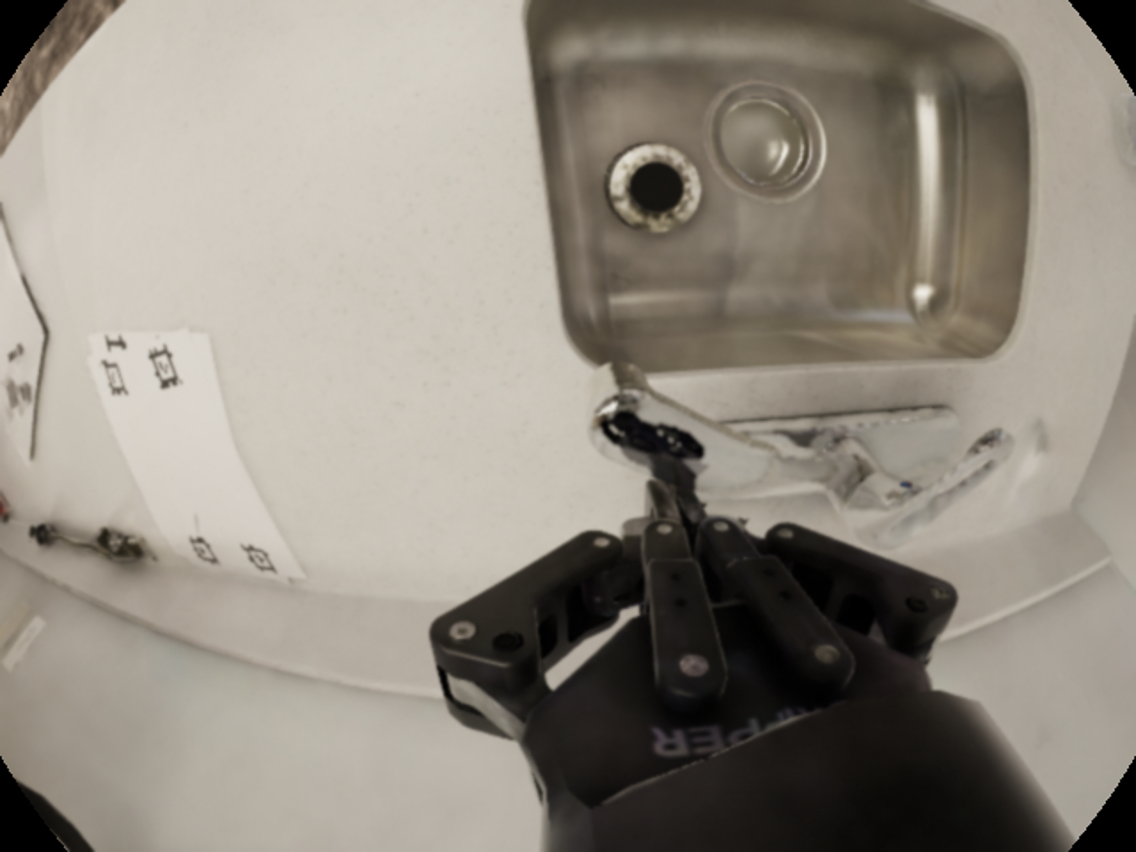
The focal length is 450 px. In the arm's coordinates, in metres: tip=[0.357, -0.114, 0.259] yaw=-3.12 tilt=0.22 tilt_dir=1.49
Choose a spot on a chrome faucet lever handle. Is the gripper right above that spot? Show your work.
Chrome faucet lever handle: pixel (897, 510)
Going straight down, the gripper lands at: (623, 315)
Gap right in the picture ≈ 0.128 m
Gap up in the picture ≈ -0.022 m
Picture right, in the arm's axes = (cos(yaw), sin(yaw)) = (cos(-3.12), sin(-3.12)) = (-1.000, -0.022)
Picture up, in the arm's axes = (-sin(yaw), cos(yaw)) = (0.022, -1.000)
Move = gap right × picture right + gap up × picture up = 0.128 × (-1.000, -0.022) + (-0.022) × (0.022, -1.000) = (-0.128, 0.019) m
Target = tip + move = (0.357, -0.114) + (-0.128, 0.019) = (0.229, -0.095) m
Distance to move = √((-0.128)² + 0.019²) = 0.129 m
Lined up (within 0.02 m)? 0.129 ≥ 0.02, so no
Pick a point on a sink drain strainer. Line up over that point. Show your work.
Sink drain strainer: pixel (671, 185)
Going straight down, the gripper lands at: (623, 315)
Gap right in the picture ≈ 0.036 m
Gap up in the picture ≈ 0.117 m
Picture right, in the arm's axes = (cos(yaw), sin(yaw)) = (cos(-3.12), sin(-3.12)) = (-1.000, -0.022)
Picture up, in the arm's axes = (-sin(yaw), cos(yaw)) = (0.022, -1.000)
Move = gap right × picture right + gap up × picture up = 0.036 × (-1.000, -0.022) + 0.117 × (0.022, -1.000) = (-0.033, -0.118) m
Target = tip + move = (0.357, -0.114) + (-0.033, -0.118) = (0.324, -0.232) m
Distance to move = √((-0.033)² + (-0.118)²) = 0.123 m
Lined up already (within 0.02 m)? 0.123 ≥ 0.02, so no
